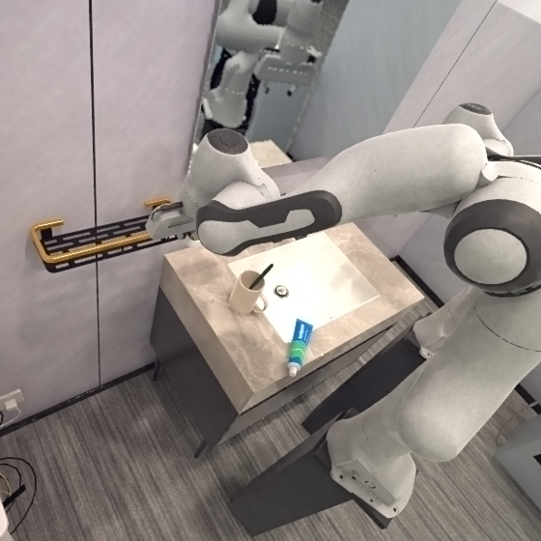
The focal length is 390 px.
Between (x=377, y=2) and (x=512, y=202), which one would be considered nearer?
(x=512, y=202)

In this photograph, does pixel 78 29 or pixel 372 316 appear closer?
pixel 78 29

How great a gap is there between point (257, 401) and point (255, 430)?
71.8cm

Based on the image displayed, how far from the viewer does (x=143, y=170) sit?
0.886 meters

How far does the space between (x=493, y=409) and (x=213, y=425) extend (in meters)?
0.891

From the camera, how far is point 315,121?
111.1 centimetres

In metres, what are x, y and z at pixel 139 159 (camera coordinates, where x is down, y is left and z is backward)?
(-0.244, 0.292, -0.858)

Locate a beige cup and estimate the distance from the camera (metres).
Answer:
(242, 294), 1.057 metres

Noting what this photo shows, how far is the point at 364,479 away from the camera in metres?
0.848

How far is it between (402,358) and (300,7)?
99.8cm

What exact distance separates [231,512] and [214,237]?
4.325 ft

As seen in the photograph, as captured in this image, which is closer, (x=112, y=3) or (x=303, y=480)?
(x=112, y=3)

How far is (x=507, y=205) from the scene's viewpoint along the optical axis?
440mm

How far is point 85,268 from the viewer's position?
1.000 meters

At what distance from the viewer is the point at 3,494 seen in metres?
1.262

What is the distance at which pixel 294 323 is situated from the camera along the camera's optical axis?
4.395ft

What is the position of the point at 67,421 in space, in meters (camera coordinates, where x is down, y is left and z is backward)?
(0.611, 0.821, -1.480)

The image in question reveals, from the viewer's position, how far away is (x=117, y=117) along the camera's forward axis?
75.2 centimetres
